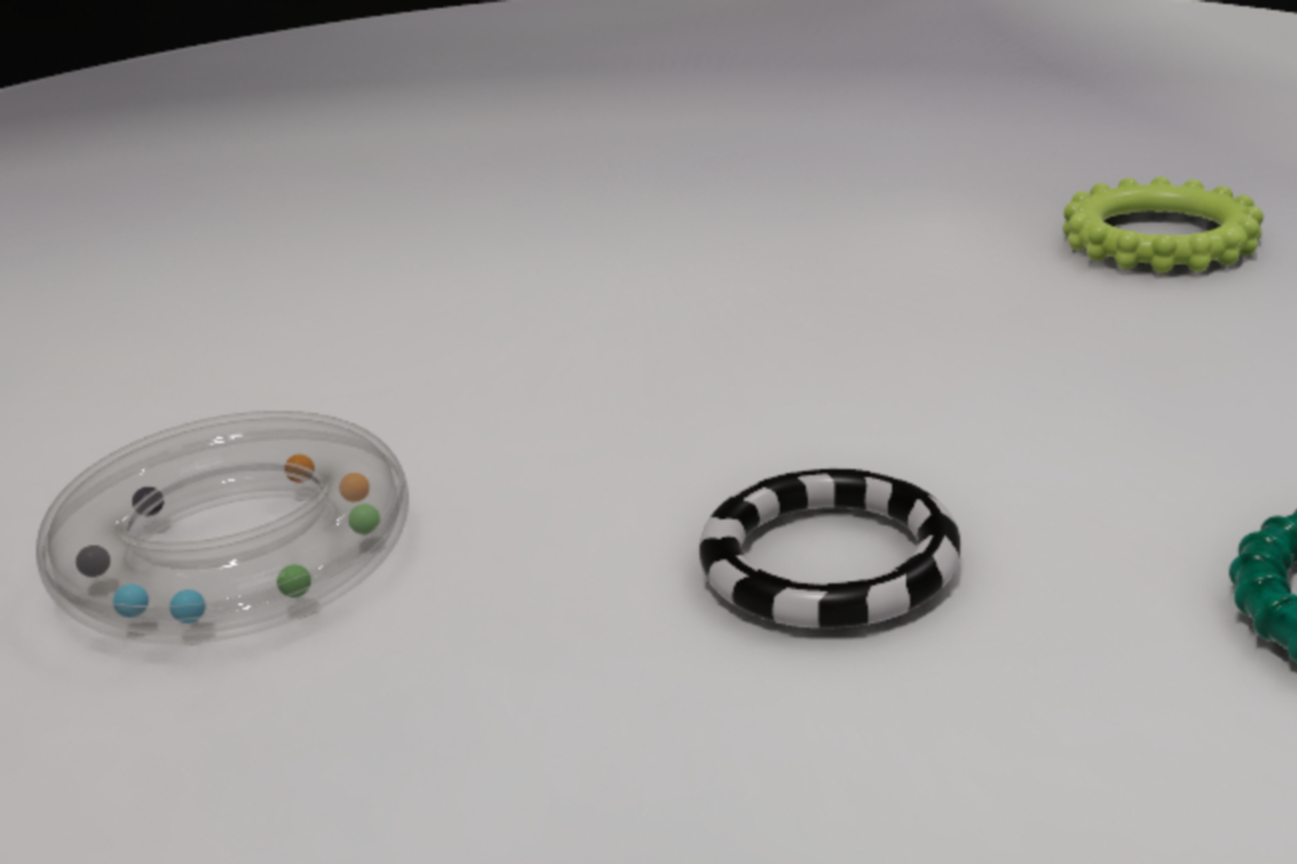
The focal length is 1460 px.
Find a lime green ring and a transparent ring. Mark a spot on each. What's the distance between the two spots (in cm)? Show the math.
Lime green ring: pixel (1231, 213), depth ≈ 50.5 cm
Transparent ring: pixel (263, 452), depth ≈ 36.8 cm
Difference in the image plane ≈ 29.8 cm
Depth difference = 50.5 - 36.8 = 13.7 cm
Distance = √(difference in the image plane² + depth difference²) = √(29.8² + 13.7²) = 32.8 cm
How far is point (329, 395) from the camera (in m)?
0.43
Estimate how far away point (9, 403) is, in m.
0.44
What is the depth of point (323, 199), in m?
0.60
